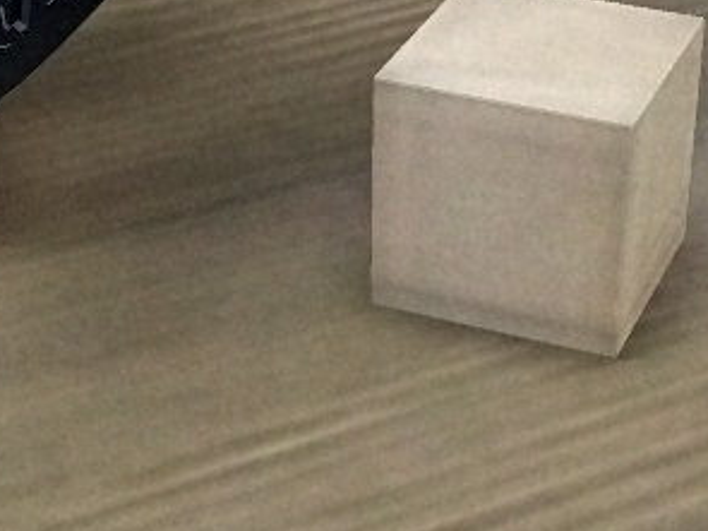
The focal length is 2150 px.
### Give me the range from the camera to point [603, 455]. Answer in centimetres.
21.7 centimeters

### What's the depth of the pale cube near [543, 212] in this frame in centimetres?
22.6 centimeters

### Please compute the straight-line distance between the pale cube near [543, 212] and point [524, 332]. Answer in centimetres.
1.5 centimeters

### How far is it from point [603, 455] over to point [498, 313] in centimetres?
2.4 centimeters

